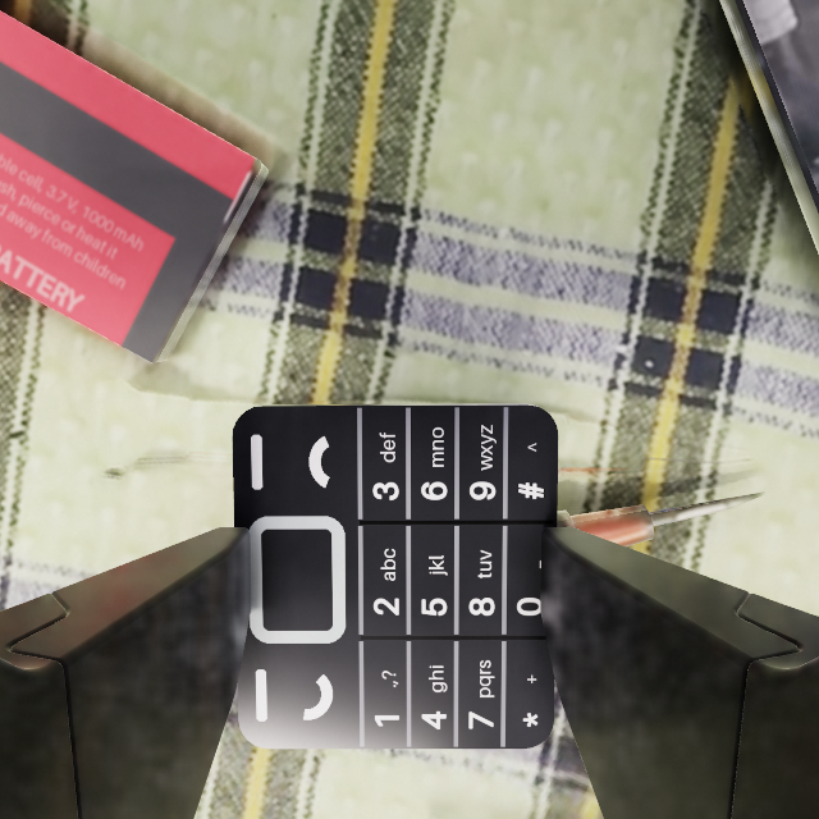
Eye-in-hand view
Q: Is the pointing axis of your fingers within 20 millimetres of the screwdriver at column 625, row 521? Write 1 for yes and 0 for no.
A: 0
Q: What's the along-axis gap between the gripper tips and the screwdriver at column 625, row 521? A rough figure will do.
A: Approx. 5 centimetres.
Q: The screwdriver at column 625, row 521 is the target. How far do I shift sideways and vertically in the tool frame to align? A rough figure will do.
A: Right: 5 centimetres; down: 1 centimetre.
